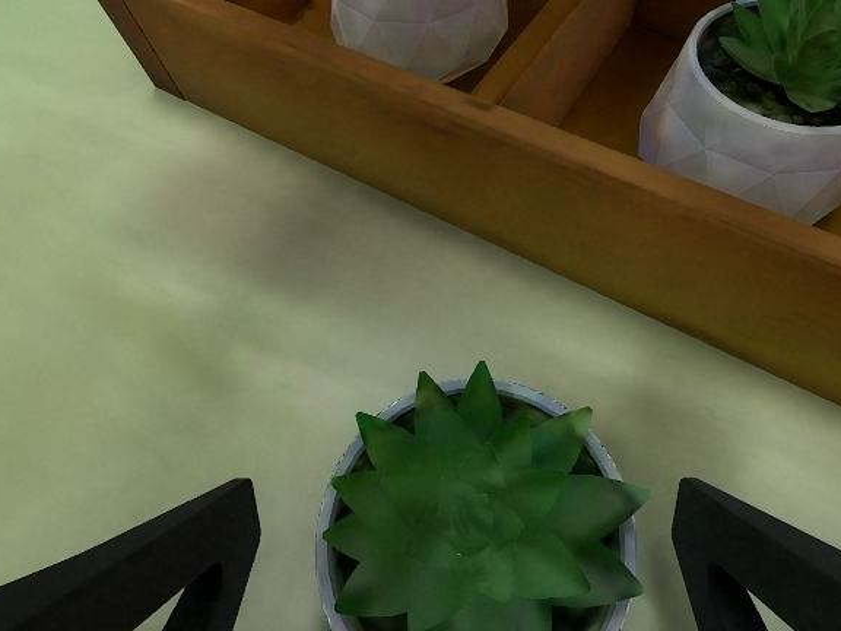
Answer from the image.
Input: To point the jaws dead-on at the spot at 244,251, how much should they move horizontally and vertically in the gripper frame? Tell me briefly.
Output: The gripper should go 7.3cm left and 2.8cm up.
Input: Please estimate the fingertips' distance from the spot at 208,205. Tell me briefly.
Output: 14.1cm from the fingertips.
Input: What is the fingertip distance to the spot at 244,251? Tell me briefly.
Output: About 11.7cm from the spot at 244,251.
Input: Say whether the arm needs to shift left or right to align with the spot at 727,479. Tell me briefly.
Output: Going by the photo, right.
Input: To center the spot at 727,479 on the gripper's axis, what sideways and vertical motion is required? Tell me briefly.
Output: Shift 6.7cm right and 1.8cm down.
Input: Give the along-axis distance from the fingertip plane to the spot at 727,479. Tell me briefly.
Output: 3.1cm in the pointing direction.
